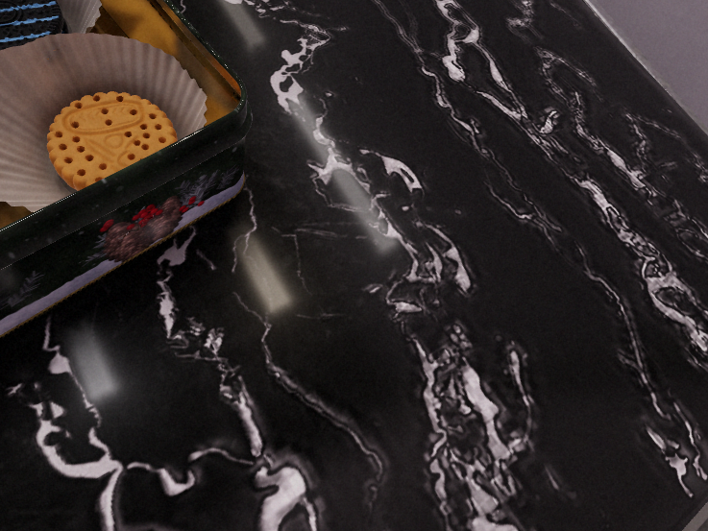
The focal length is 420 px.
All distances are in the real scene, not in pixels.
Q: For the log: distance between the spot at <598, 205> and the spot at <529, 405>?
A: 4.9 inches
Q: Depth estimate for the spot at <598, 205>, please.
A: 9.7 inches
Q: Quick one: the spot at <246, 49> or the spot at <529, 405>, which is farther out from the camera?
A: the spot at <246, 49>
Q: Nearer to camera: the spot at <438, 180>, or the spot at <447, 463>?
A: the spot at <447, 463>
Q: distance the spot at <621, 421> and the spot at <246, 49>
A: 10.1 inches
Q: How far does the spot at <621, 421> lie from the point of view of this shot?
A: 7.9 inches
